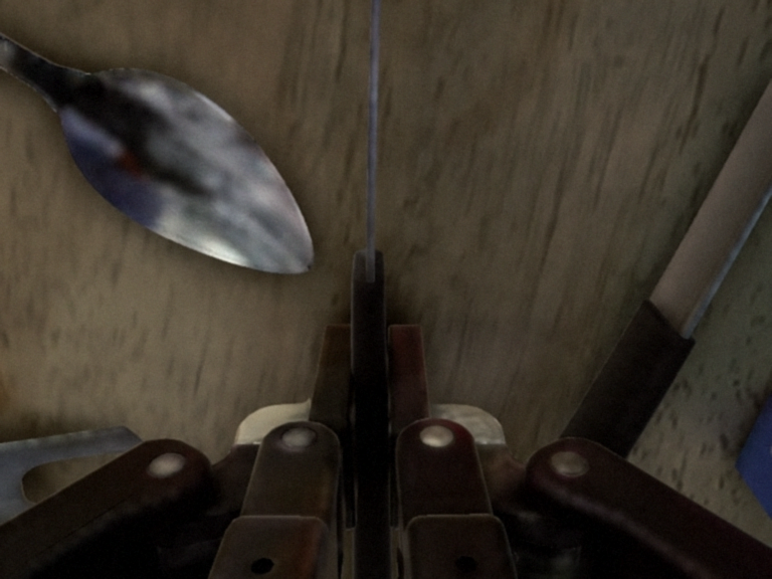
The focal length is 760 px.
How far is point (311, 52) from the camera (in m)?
0.137
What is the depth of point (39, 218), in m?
0.150
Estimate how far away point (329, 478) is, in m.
0.106
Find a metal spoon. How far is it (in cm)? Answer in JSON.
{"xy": [184, 175], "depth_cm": 14.4}
